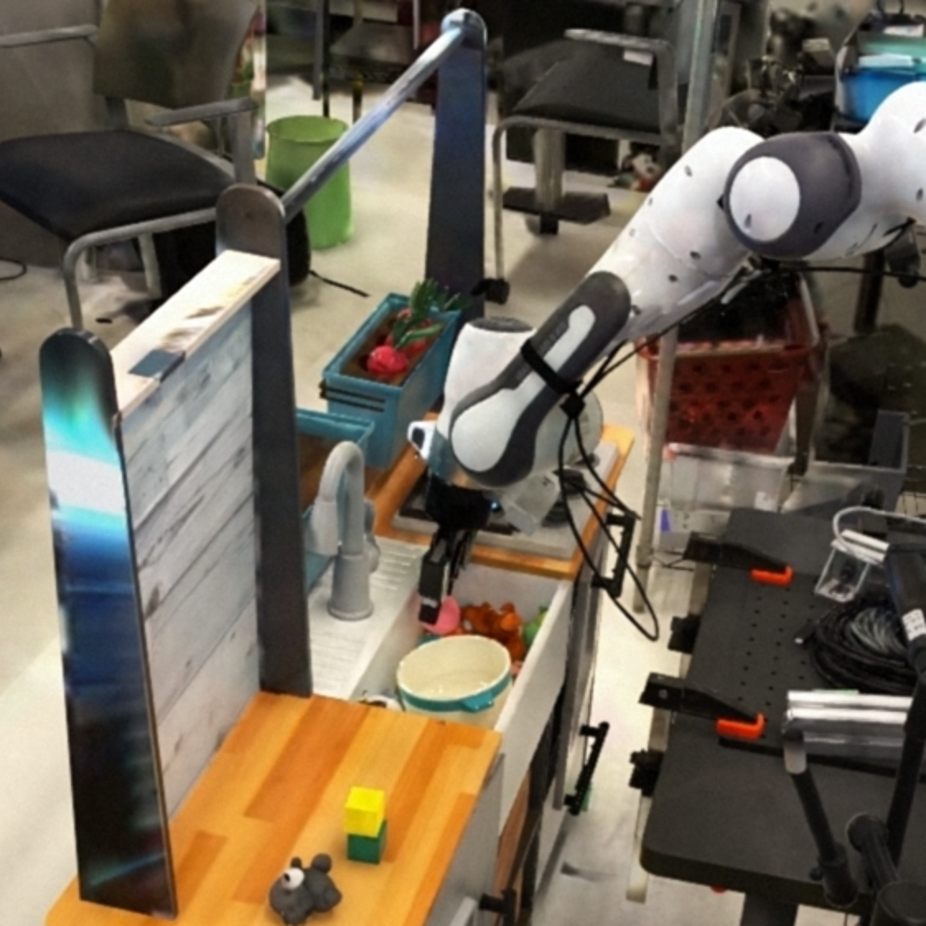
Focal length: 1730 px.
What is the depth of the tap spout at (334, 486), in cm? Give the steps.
True span ~ 10.6 cm
Opposite edges: (334, 448), (334, 555)
Span in the image = 555 - 448 = 107 px
Depth = focal length * true span / span in the image = 1730 * 10.6 / 107 = 171.4 cm
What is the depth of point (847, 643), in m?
1.628
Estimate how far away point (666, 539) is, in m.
2.933
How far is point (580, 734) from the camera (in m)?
2.399
